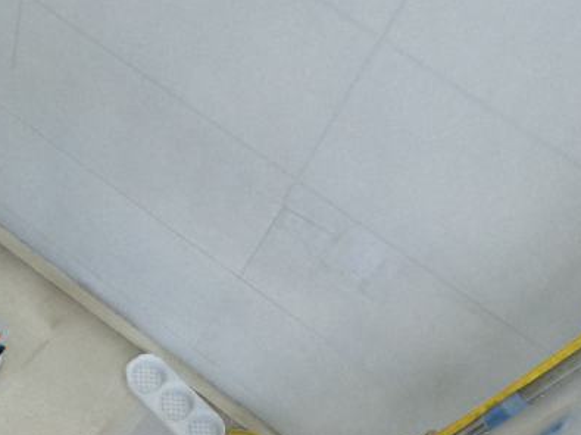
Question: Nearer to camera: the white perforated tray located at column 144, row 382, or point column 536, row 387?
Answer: point column 536, row 387

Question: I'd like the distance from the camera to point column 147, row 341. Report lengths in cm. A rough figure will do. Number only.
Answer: 164

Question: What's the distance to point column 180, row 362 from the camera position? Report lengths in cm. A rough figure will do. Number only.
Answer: 163

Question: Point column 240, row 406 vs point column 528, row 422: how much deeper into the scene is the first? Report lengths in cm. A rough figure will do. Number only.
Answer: 44

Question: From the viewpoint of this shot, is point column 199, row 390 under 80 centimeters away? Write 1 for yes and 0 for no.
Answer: 0

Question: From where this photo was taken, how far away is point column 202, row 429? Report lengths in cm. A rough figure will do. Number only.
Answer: 160

